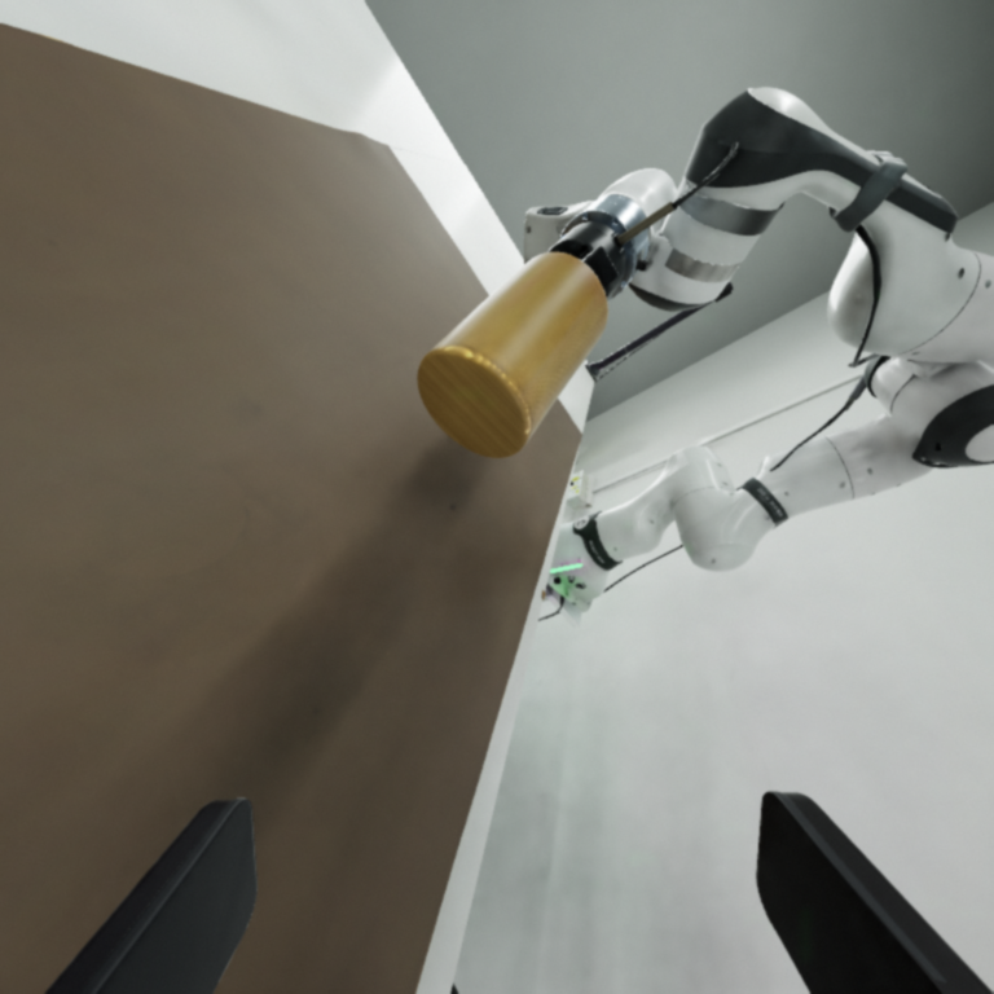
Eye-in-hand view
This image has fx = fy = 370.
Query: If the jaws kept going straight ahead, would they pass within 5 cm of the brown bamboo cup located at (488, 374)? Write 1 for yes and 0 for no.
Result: 0
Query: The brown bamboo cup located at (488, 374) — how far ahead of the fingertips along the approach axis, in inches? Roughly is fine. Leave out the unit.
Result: 5
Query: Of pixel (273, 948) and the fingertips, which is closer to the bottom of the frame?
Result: pixel (273, 948)
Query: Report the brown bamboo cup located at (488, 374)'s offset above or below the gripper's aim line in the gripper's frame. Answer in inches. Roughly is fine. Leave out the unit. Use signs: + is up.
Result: 4
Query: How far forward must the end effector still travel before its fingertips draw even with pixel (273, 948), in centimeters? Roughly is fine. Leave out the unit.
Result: 14
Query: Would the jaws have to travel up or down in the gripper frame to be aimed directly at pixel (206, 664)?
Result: down
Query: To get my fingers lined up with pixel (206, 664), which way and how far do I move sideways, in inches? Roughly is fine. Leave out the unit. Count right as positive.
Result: -8
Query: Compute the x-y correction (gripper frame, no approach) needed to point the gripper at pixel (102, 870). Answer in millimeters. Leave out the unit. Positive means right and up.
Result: [-220, -161]
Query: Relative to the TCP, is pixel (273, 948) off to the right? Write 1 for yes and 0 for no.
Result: 0
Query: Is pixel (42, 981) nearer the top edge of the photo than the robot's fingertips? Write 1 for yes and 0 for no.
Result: 0
